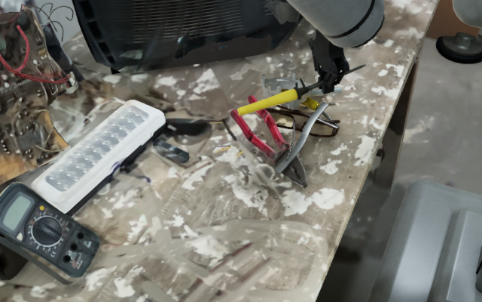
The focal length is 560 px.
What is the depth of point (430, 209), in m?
1.38
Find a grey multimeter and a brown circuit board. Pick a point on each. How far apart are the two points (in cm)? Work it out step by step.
Grey multimeter: pixel (71, 244), depth ~ 77.1 cm
Brown circuit board: pixel (28, 135), depth ~ 91.7 cm
Difference across the image ~ 19.0 cm
Depth difference = 91.7 - 77.1 = 14.6 cm
Straight-line distance = sqrt(difference across the image**2 + depth difference**2) = sqrt(19.0**2 + 14.6**2) = 24.0 cm
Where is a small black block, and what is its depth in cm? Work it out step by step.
Location: (171, 151)
Edge pixels: (153, 142), (188, 159)
Span in the image = sqrt((188 - 153)**2 + (159 - 142)**2) = 39 px
Actual span ~ 6.7 cm
Distance = focal length * actual span / span in the image = 560 * 6.7 / 39 = 96.2 cm
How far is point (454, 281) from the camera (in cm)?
119.2
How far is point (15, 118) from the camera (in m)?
0.91
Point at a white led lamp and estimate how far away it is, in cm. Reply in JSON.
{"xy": [103, 162], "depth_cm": 89.2}
